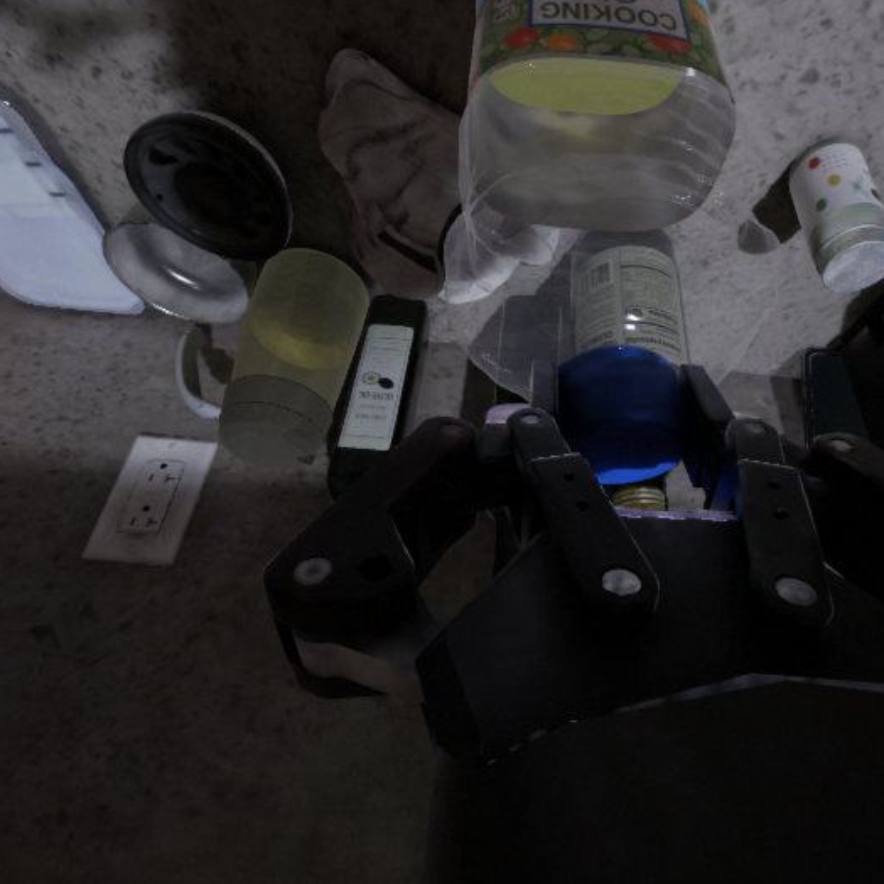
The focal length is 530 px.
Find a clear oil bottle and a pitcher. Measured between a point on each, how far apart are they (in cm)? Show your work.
Clear oil bottle: pixel (574, 179), depth ≈ 16.2 cm
Pitcher: pixel (277, 397), depth ≈ 39.6 cm
Gap in the image plane ≈ 20.3 cm
Depth gap = 39.6 - 16.2 = 23.4 cm
Straight-line distance = √(gap in the image plane² + depth gap²) = √(20.3² + 23.4²) = 31.0 cm
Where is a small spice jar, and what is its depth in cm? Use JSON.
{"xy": [824, 171], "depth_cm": 34.8}
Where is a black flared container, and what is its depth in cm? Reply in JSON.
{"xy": [198, 152], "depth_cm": 33.7}
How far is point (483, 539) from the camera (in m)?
0.469
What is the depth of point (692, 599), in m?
0.084
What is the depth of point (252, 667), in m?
0.397
